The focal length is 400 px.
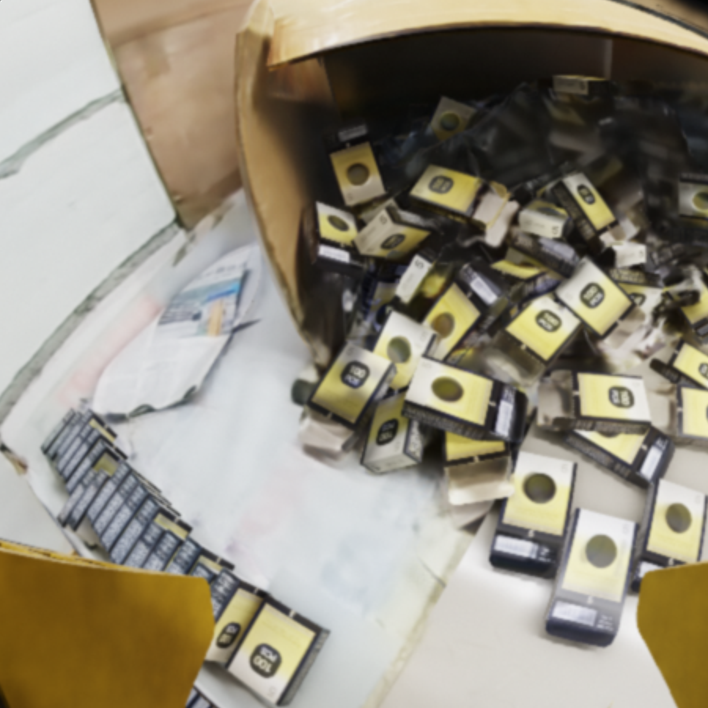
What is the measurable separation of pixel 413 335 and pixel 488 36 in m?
0.579

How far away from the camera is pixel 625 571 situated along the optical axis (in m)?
0.188

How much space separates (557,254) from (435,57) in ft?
1.575

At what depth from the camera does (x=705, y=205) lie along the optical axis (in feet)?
0.917

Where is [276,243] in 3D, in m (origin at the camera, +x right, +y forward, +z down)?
(-0.068, 0.332, -0.096)

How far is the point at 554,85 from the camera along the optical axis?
338 mm

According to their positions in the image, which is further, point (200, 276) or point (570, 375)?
point (200, 276)

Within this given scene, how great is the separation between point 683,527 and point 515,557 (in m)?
0.133

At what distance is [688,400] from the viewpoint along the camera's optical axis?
25.4cm

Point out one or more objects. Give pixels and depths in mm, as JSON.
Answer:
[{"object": "empty small box", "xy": [486, 463], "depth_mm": 281}]

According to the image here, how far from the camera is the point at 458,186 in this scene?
0.357 m

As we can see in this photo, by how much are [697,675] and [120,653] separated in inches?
3.84

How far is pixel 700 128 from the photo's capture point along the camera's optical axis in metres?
0.333

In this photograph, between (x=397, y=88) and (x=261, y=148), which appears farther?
(x=397, y=88)

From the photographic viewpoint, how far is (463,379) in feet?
0.971

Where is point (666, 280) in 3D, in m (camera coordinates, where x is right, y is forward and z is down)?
(0.330, 0.332, -0.093)

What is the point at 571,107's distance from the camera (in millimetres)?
344

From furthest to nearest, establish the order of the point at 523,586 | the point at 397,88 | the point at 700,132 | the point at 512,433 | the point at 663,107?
the point at 397,88 → the point at 700,132 → the point at 663,107 → the point at 512,433 → the point at 523,586
